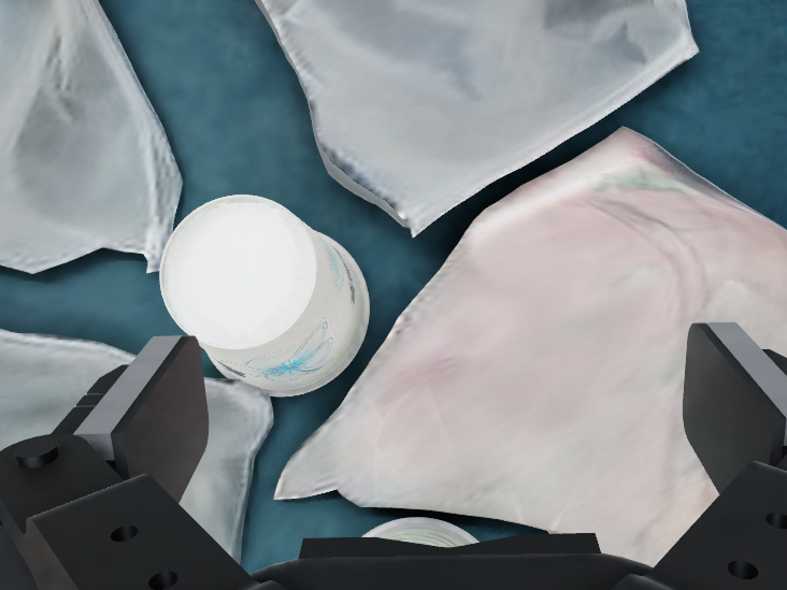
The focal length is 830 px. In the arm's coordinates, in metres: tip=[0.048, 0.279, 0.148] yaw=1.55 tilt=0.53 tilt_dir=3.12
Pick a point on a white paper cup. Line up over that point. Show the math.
White paper cup: pixel (276, 278)
Where the gripper would land: (443, 407)
Error right in the image: about -0.054 m
Error up in the image: about 0.041 m
Image right, in the arm's axes = (cos(yaw), sin(yaw)) = (cos(1.55), sin(1.55)) = (0.021, 1.000)
Image up, in the arm's axes = (-sin(yaw), cos(yaw)) = (-1.000, 0.021)
Move = error right * image right + error up * image up = -0.054 * (0.021, 1.000) + 0.041 * (-1.000, 0.021) = (-0.042, -0.053) m
Target = tip + move = (0.048, 0.279) + (-0.042, -0.053) = (0.006, 0.226) m
Length of the move = sqrt((-0.042)^2 + (-0.053)^2) = 0.068 m
Lined up to begin with (within 0.02 m)? 0.068 >= 0.02, so no
